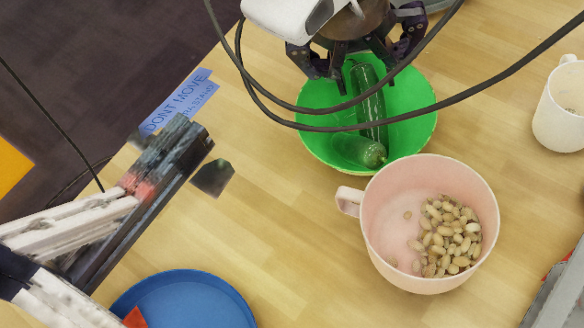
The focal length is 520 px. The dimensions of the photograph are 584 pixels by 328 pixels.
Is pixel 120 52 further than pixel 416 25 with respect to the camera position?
Yes

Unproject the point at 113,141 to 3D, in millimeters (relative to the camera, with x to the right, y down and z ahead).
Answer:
(-543, -67, 1587)

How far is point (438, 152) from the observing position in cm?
60.9

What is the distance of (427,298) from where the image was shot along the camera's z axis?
1.758 ft

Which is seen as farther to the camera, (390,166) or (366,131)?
(366,131)

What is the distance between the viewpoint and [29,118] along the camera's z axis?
66.22 inches

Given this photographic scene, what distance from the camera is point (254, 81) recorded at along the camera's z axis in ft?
1.408

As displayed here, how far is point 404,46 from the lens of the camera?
20.97 inches

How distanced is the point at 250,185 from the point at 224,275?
0.112 metres

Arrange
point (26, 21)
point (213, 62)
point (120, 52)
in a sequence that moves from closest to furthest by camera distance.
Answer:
point (213, 62)
point (120, 52)
point (26, 21)

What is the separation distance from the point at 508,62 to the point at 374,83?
0.618 ft

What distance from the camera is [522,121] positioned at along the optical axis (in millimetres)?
610

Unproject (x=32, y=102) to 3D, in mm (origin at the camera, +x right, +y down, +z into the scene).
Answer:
(-852, -202, 1713)

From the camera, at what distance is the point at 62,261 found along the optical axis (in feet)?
1.883

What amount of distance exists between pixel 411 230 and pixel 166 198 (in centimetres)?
28.9

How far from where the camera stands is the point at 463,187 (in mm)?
531

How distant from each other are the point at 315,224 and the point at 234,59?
0.234 metres

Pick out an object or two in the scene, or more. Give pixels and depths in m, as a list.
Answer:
- pink container (462,182): 0.525 m
